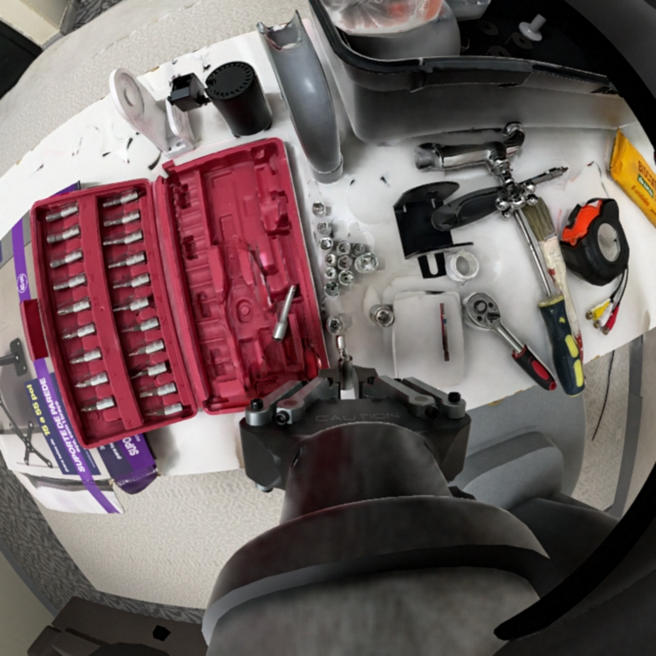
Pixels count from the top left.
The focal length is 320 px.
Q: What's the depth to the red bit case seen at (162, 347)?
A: approx. 26.7 cm
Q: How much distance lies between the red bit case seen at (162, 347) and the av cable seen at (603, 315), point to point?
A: approx. 46.5 cm
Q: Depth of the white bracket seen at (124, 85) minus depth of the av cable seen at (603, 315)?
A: approx. -8.9 cm
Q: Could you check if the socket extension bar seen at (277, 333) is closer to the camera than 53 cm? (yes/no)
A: yes
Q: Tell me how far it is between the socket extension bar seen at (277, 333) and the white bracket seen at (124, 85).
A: approx. 26.6 cm
